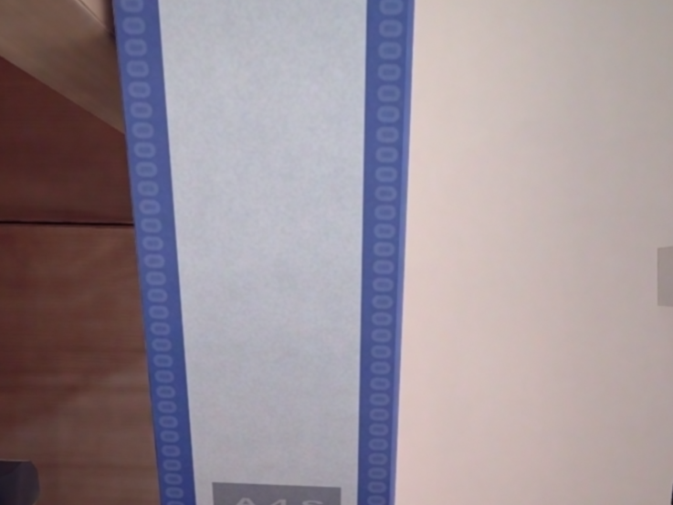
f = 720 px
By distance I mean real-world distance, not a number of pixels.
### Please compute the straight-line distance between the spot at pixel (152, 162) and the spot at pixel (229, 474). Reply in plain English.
Straight-line distance, the spot at pixel (152, 162) to the spot at pixel (229, 474): 4.7cm.

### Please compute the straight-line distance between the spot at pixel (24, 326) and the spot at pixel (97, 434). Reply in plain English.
Straight-line distance, the spot at pixel (24, 326) to the spot at pixel (97, 434): 12.4cm.

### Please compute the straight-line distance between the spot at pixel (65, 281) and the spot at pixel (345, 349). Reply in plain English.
Straight-line distance, the spot at pixel (65, 281) to the spot at pixel (345, 349): 62.5cm.

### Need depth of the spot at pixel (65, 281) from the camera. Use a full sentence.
The z-distance from the camera to the spot at pixel (65, 281) is 66.7cm.

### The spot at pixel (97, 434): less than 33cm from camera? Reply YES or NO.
NO

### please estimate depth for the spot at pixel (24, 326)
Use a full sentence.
The spot at pixel (24, 326) is at a depth of 67.6cm.

